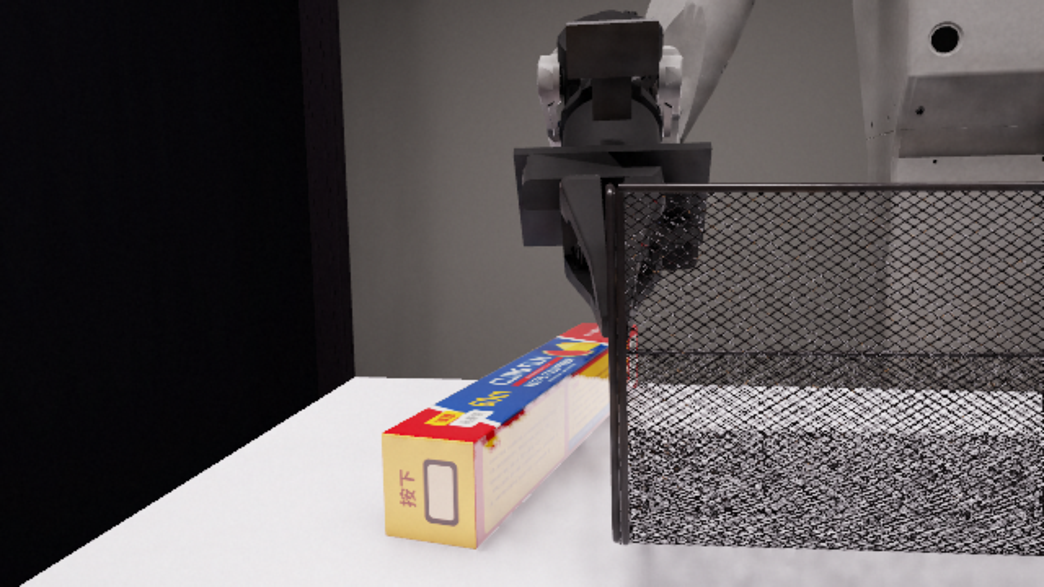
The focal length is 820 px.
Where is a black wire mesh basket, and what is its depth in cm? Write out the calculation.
Position in the image: (614, 211)
Edge pixels: (608, 368), (1039, 368)
Size in pixels = 1039 - 608 = 431 px
Physical size ~ 16.1 cm
Depth = focal length * physical size / size in pixels = 820 * 16.1 / 431 = 30.6 cm
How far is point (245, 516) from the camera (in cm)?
43.6
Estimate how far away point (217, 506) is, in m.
0.450
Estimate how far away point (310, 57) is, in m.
2.128
